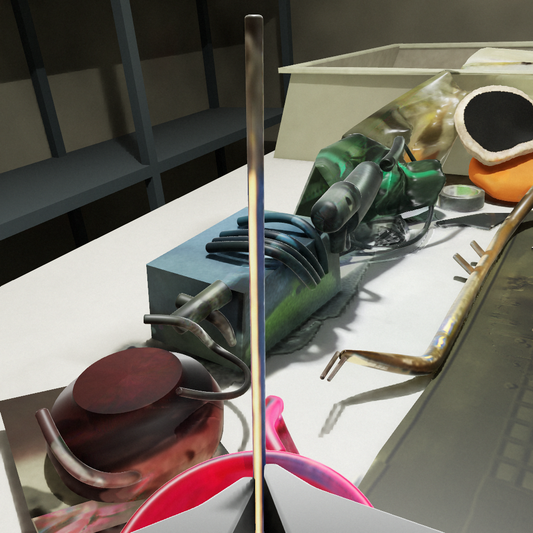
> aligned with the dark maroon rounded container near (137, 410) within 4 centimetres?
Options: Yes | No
No
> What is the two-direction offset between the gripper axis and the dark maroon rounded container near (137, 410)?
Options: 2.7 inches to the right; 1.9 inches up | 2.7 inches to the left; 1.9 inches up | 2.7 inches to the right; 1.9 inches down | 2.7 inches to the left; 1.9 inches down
2.7 inches to the left; 1.9 inches down
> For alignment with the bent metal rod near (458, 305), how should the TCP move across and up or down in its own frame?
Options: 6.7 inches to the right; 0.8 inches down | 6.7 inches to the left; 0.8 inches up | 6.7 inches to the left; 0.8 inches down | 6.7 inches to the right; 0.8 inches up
6.7 inches to the right; 0.8 inches down
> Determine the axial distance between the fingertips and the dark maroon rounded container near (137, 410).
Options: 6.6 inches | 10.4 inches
6.6 inches
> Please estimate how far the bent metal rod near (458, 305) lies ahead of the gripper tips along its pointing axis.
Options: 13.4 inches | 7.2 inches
13.4 inches
